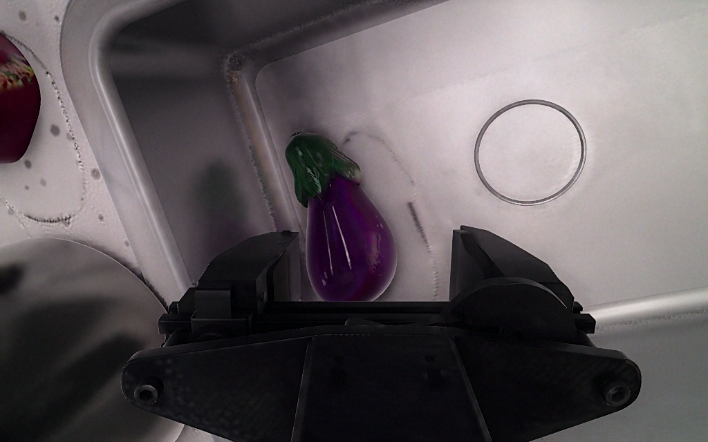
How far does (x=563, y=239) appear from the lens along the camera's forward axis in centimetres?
19.6

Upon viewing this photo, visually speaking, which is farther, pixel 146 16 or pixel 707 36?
pixel 707 36

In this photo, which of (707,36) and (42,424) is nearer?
(42,424)

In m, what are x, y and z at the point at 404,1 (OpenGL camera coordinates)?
(0.019, 0.081, -0.184)

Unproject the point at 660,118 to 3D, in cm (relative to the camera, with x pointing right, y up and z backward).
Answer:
(10.9, 3.6, -17.7)

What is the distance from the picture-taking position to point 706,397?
151mm

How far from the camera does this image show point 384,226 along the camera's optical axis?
20.6 centimetres

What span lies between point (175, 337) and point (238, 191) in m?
0.093

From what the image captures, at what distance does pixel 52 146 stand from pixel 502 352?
14.7 cm

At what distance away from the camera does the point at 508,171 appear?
19.4 cm

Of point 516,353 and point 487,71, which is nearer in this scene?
point 516,353

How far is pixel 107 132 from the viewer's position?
5.83 inches

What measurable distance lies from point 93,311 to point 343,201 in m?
0.096

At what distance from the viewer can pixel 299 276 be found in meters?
0.160

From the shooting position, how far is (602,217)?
19.0 cm

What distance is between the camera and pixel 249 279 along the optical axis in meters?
0.113
